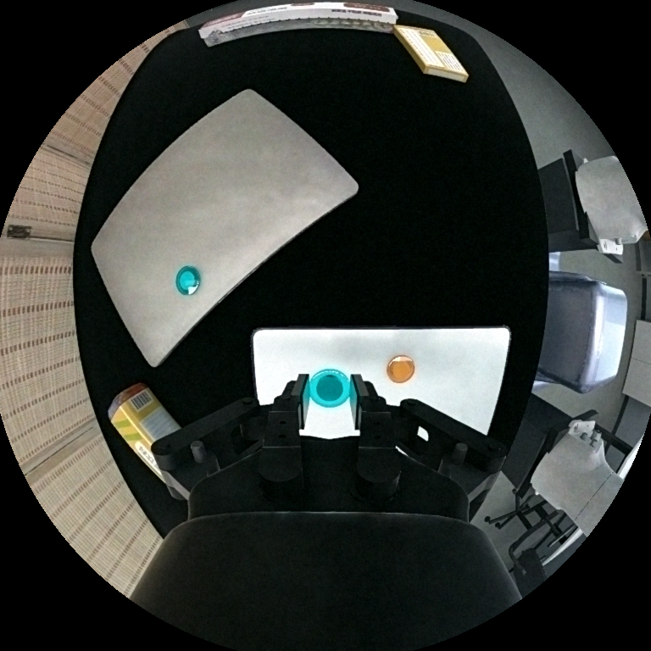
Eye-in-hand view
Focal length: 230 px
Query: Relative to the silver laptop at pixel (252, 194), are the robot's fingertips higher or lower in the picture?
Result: Lower
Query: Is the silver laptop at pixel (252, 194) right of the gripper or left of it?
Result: Left
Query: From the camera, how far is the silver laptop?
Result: 19.2 cm
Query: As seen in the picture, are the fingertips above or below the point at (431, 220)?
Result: Below
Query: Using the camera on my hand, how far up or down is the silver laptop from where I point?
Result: 16.1 cm up
